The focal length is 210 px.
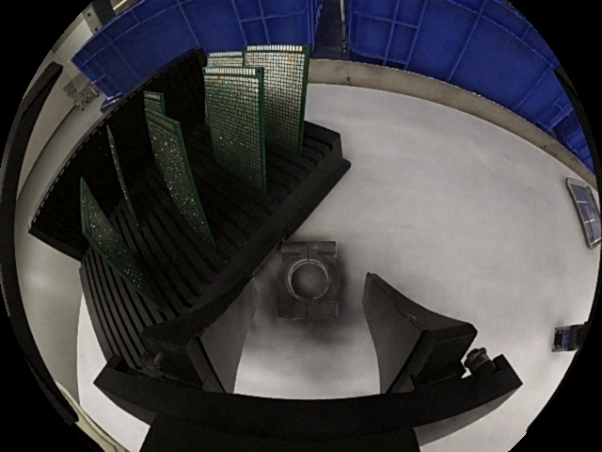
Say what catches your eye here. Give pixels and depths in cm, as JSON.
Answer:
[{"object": "green circuit board", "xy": [245, 128], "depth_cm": 10.8}, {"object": "grey metal clamp block", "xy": [323, 252], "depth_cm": 13.6}]

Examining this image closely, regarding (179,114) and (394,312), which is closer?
(394,312)

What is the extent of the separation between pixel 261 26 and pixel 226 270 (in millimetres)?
263

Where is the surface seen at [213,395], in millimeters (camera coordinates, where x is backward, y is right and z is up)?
(-36, -21, -40)

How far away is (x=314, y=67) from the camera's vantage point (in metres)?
0.217

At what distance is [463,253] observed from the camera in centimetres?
14.0

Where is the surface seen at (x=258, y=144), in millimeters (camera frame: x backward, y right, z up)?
(-109, -24, 45)

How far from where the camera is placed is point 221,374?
66mm

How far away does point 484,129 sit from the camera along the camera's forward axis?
20.2 cm

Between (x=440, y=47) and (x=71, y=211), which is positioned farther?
(x=440, y=47)

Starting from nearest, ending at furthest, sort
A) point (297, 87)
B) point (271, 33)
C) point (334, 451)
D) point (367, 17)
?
point (334, 451) < point (297, 87) < point (367, 17) < point (271, 33)

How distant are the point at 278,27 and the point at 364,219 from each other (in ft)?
0.779

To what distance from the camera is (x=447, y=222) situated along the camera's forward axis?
0.498 ft

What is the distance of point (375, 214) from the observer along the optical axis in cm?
15.9

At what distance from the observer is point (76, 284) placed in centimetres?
88.3

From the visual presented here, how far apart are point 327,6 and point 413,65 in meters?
0.287

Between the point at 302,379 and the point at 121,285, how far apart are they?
0.148 meters

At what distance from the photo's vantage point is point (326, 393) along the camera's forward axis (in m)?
0.110
